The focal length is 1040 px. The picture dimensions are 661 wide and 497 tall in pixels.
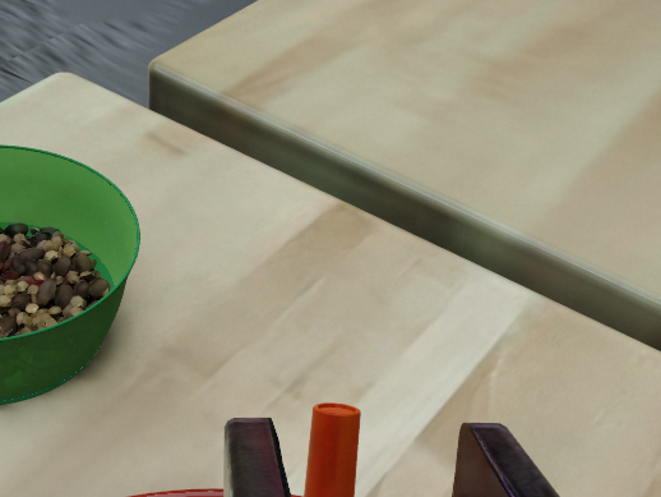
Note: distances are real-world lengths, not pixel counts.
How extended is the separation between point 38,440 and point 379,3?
40.6 cm

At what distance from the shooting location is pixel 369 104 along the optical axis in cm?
58.5

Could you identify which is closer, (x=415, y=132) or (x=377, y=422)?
(x=377, y=422)

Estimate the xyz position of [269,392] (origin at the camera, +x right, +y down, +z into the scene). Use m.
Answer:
(-0.024, 0.056, 0.406)

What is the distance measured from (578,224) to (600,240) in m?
0.014

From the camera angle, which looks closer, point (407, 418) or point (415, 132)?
point (407, 418)

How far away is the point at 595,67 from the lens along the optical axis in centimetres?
64.6

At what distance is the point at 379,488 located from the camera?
37.6cm

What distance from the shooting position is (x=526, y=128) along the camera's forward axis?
22.97 inches

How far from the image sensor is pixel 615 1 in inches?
28.26

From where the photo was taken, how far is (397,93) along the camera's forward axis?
23.48 inches

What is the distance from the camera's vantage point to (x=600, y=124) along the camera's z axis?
1.952ft

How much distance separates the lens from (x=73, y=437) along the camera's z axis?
0.373 m

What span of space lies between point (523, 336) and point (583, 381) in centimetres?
3.2

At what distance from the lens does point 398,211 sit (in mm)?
538

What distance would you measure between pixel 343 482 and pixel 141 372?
0.697 ft

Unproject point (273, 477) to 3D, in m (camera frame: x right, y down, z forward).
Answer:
(-0.008, 0.031, 0.140)

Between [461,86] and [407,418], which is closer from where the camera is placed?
[407,418]

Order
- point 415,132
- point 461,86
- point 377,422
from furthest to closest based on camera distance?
1. point 461,86
2. point 415,132
3. point 377,422

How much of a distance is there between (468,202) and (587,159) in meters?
0.082

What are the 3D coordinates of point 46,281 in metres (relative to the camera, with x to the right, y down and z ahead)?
(-0.114, 0.013, 0.411)

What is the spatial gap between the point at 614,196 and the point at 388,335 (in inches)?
6.52

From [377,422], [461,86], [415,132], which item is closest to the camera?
[377,422]
